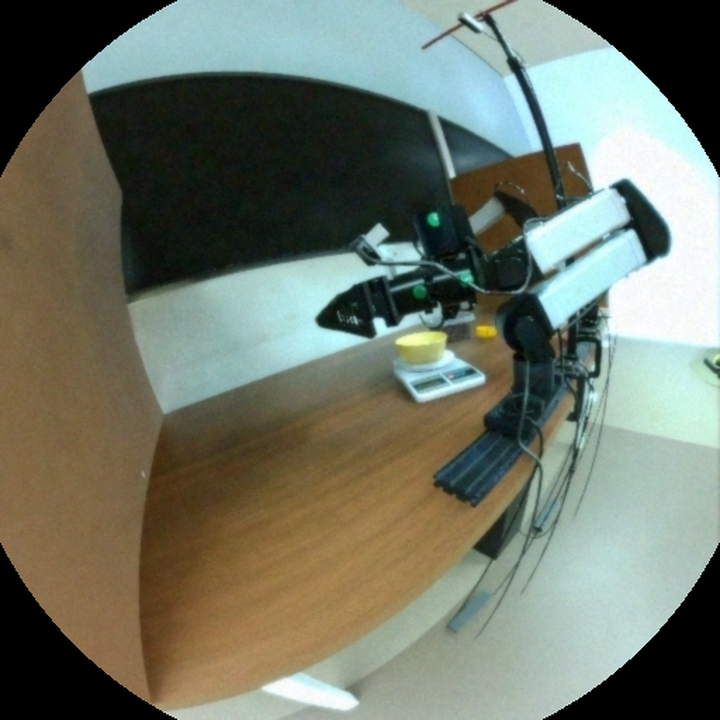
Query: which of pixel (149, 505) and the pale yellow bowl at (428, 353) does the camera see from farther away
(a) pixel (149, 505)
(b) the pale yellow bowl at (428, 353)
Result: b
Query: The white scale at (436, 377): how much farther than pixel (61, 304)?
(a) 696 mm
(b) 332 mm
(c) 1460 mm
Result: b
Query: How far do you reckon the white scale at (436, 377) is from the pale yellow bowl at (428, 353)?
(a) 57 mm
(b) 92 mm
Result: a
